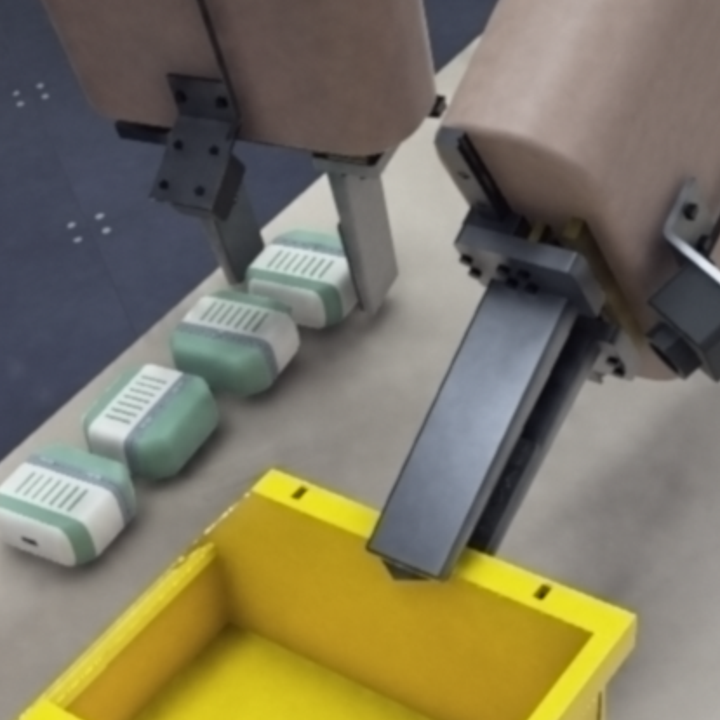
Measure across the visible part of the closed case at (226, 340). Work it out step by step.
Real size ≈ 5.0 cm
Opposite edges: (174, 329), (291, 355)
Size in pixels = √((291 − 174)² + (355 − 329)²) = 120 px
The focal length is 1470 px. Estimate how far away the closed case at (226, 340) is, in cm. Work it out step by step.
Distance from the camera = focal length × real size / size in pixels = 1470 × 5.0 / 120 = 61.2 cm
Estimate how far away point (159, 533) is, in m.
0.558
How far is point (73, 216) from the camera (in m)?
2.310
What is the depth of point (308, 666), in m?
0.490
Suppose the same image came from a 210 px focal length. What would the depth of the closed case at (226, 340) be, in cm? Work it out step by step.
Distance from the camera = focal length × real size / size in pixels = 210 × 5.0 / 120 = 8.8 cm
